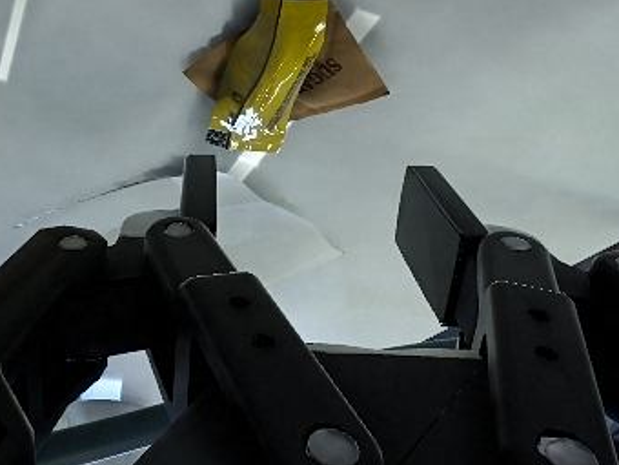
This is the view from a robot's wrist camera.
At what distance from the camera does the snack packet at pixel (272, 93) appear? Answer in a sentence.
The snack packet at pixel (272, 93) appears at a camera distance of 216 mm.
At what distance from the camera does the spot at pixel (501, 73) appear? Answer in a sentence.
The spot at pixel (501, 73) appears at a camera distance of 247 mm.
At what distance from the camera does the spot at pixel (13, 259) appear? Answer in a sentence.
The spot at pixel (13, 259) appears at a camera distance of 108 mm.
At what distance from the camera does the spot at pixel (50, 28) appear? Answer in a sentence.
The spot at pixel (50, 28) appears at a camera distance of 208 mm.
